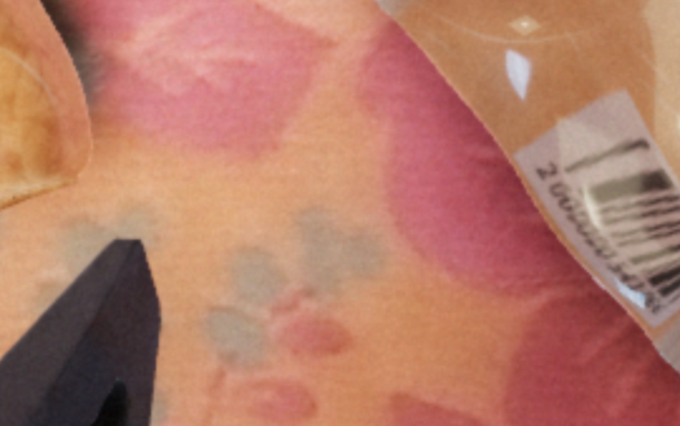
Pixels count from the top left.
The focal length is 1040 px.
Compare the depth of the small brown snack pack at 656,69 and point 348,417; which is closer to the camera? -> The small brown snack pack at 656,69
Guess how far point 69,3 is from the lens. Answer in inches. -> 6 in
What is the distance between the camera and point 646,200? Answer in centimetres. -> 14 cm
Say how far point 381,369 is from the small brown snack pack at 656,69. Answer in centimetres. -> 6 cm
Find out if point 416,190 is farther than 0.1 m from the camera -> Yes
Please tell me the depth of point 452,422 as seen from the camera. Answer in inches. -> 7 in
